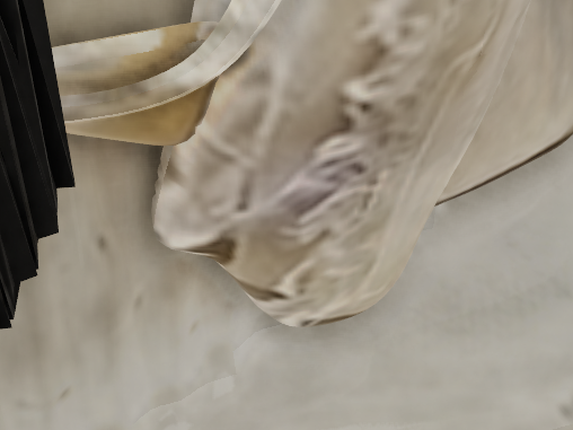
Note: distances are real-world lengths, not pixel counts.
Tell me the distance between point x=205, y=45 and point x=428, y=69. about 1.6 in
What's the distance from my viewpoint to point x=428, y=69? about 5.5 in
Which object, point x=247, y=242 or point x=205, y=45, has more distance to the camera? point x=247, y=242
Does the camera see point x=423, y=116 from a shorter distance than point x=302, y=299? yes
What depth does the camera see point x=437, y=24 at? about 5.2 in
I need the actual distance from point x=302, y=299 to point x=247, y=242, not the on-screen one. about 1.1 in
